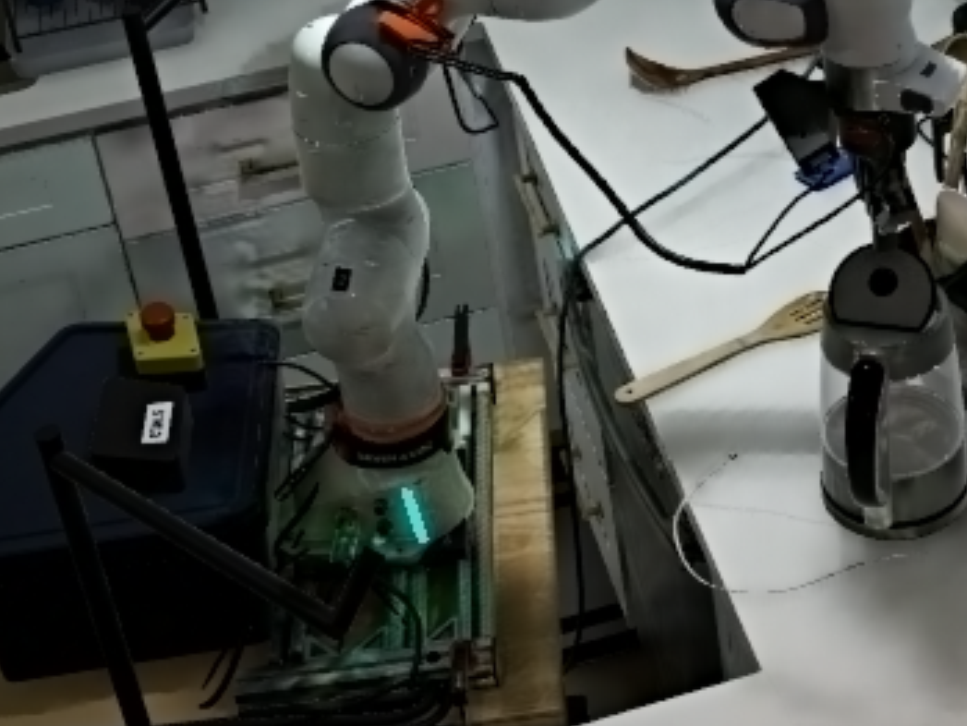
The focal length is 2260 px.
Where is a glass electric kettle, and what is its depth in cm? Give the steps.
Position in the image: (871, 378)
Opposite edges: (820, 390), (961, 380)
Size in the image = √((961 - 820)² + (390 - 380)²) = 141 px
True size ≈ 13.8 cm
Depth = focal length × true size / size in the image = 2260 × 13.8 / 141 = 221.2 cm
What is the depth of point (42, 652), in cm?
245.0
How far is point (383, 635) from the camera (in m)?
2.435
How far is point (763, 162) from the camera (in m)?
2.865
